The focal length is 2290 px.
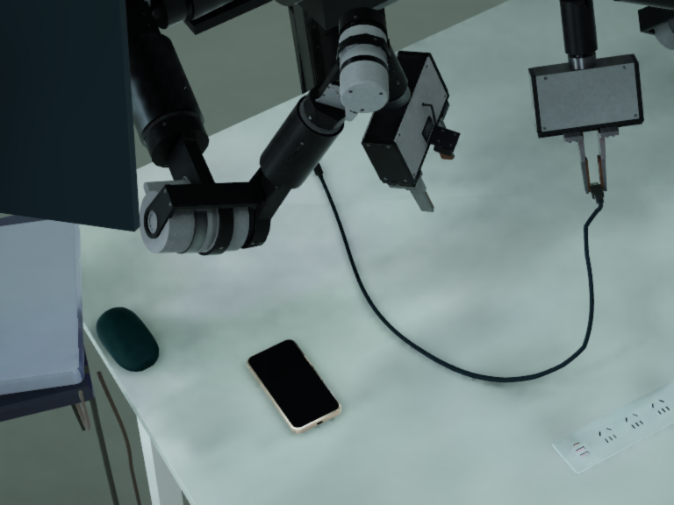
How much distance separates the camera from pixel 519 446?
296.9 centimetres

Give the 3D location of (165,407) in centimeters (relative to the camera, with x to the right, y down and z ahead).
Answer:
(-23.1, 20.8, 308.3)

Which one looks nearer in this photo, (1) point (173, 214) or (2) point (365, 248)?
(1) point (173, 214)

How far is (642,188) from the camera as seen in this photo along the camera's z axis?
128.73 inches

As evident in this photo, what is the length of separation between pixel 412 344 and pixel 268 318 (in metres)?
0.211

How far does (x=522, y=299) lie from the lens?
3147 millimetres

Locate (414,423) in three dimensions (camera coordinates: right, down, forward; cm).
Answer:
(10.2, 22.5, 301.6)

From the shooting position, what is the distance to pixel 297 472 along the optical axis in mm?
2980

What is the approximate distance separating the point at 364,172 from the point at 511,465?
0.593 m

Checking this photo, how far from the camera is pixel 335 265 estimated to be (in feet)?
10.602

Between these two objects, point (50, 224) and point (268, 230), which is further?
point (50, 224)

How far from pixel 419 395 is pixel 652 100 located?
2.130 feet

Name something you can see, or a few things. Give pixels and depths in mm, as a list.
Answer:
- white power strip [658,412]: 2980 mm
- black usb cable [585,230]: 2965 mm
- dark phone [307,396]: 3052 mm
- dark mouse [126,332]: 3137 mm

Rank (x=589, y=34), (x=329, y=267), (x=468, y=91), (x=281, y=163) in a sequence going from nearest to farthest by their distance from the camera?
(x=281, y=163) < (x=589, y=34) < (x=329, y=267) < (x=468, y=91)

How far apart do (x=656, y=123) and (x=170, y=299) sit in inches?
29.95

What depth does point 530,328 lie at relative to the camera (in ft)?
10.200

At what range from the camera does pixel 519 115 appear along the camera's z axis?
340.4cm

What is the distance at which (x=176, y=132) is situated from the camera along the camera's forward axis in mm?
2864
